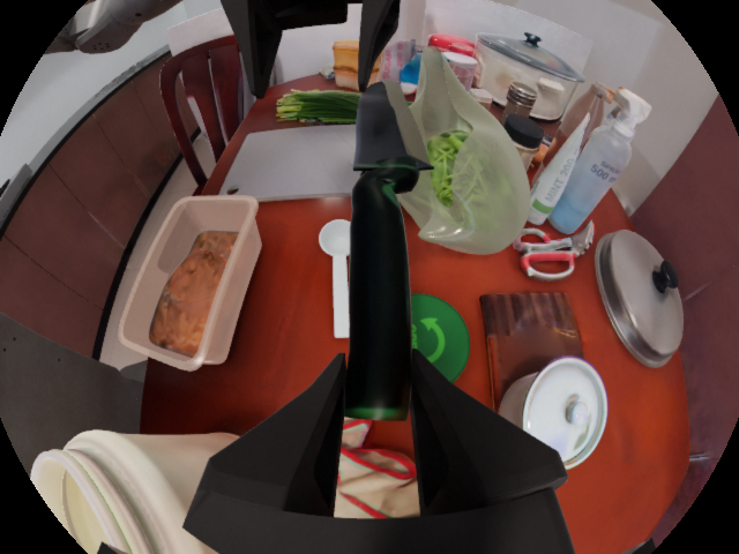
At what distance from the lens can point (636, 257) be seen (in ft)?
0.925

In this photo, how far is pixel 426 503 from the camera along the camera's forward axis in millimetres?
68

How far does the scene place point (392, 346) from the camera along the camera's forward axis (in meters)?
0.100

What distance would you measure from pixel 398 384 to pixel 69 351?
0.423m

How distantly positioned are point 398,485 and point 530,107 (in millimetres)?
660

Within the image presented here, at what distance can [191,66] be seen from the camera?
21.41 inches

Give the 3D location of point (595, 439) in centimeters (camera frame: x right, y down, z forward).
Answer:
(19.6, 14.1, 14.8)

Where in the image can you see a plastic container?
(240, 271)

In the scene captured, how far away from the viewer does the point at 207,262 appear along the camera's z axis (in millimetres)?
294

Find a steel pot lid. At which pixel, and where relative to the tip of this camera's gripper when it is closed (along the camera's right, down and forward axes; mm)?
(634,313), offset (370, 15, 139)

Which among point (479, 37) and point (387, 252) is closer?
point (387, 252)

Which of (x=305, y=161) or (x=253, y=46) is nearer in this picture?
(x=253, y=46)

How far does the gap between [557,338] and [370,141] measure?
29.2cm

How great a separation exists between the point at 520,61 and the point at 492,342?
1.954ft

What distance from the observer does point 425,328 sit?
0.254 meters

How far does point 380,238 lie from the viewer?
0.415 ft

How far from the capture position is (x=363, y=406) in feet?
0.291

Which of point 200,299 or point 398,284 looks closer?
point 398,284

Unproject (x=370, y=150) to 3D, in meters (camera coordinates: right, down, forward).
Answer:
(0.000, -0.084, 0.169)

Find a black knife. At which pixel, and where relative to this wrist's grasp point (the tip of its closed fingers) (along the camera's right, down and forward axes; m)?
[385,244], offset (0.004, -0.052, 0.012)
